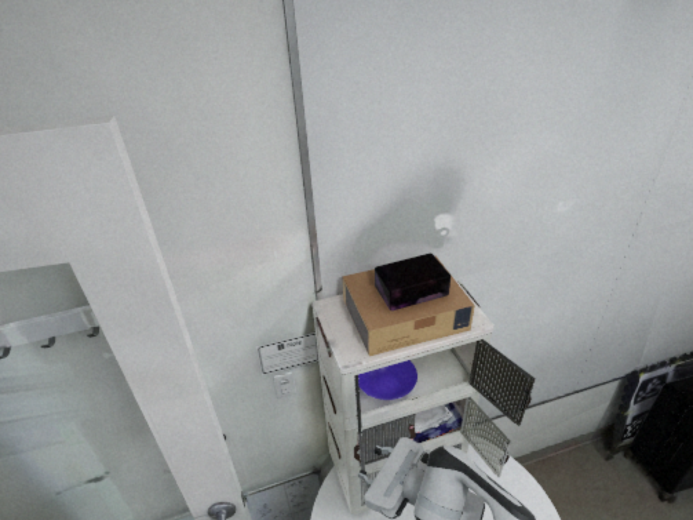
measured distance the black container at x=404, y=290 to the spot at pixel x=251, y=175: 1.6 ft.
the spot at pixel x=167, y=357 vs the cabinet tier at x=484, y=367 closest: The spot at pixel x=167, y=357.
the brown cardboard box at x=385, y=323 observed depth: 4.2 ft.
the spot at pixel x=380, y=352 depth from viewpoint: 4.3 ft.
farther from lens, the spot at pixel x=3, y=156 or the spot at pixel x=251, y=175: The spot at pixel x=251, y=175.
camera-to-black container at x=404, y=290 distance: 4.2 ft.
